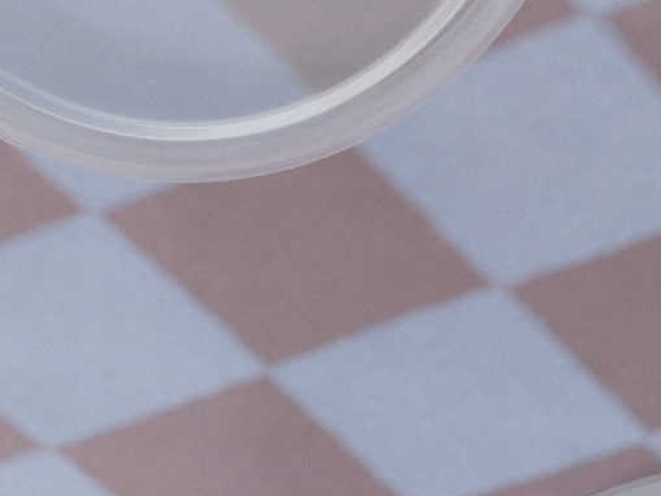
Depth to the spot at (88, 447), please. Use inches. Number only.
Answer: 6.9
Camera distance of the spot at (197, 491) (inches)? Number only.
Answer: 7.1
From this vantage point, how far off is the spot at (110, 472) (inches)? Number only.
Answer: 7.0
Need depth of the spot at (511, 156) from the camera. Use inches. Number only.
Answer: 6.2
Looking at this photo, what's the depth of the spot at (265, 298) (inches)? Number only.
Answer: 6.5
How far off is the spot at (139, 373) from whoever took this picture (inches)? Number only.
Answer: 6.7
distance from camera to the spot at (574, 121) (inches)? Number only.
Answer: 6.1
